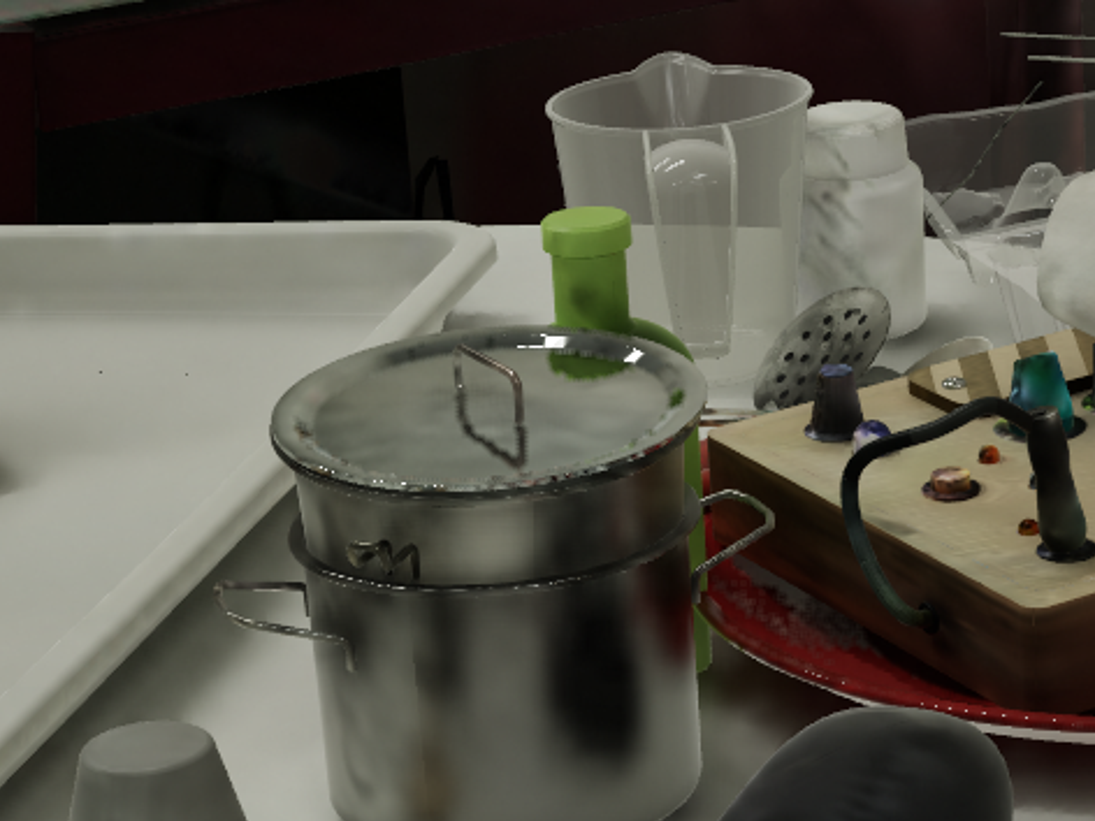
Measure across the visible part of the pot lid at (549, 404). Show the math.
Physical size ≈ 9.9 cm
Edge pixels: (271, 424), (707, 393)
Apparent size = √((707 - 271)² + (424 - 393)²) = 437 px
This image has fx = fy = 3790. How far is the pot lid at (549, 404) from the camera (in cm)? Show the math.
Distance = focal length × physical size / apparent size = 3790 × 9.9 / 437 = 85.9 cm
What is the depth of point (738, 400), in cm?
117.5
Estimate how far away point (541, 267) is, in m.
1.334
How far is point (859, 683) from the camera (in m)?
0.892
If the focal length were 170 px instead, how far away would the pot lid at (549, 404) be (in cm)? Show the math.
Distance = focal length × physical size / apparent size = 170 × 9.9 / 437 = 3.9 cm
